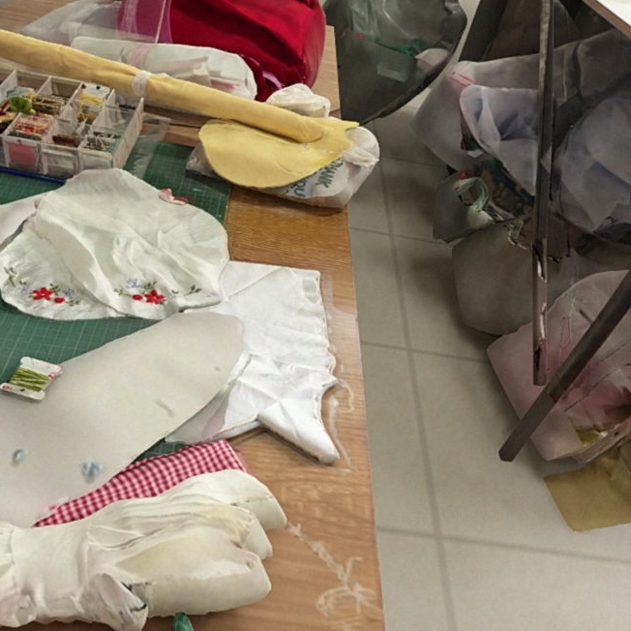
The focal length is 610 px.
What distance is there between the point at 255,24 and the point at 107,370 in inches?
23.46

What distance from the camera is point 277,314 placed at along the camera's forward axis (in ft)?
2.042

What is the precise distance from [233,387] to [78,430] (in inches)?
5.23

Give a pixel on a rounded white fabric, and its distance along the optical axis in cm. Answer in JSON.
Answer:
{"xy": [95, 246], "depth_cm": 62.8}

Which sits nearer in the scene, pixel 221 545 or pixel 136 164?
pixel 221 545

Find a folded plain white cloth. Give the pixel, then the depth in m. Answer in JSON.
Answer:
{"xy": [269, 378], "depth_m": 0.542}

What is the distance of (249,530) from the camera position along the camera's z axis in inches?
14.50

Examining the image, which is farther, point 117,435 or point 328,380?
point 328,380

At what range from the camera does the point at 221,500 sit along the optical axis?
1.237ft

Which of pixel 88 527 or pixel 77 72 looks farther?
pixel 77 72

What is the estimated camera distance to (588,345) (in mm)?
1279

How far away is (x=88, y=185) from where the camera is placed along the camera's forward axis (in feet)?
2.327

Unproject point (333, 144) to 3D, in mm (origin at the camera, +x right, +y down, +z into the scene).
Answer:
(20, -221, 828)

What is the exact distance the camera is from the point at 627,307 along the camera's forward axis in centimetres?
121.5

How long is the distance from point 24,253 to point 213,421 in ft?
0.905

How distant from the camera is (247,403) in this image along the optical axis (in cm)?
51.0

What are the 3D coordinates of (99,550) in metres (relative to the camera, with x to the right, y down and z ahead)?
(-0.128, 0.139, 0.341)

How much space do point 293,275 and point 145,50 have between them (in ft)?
1.444

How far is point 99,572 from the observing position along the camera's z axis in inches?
13.14
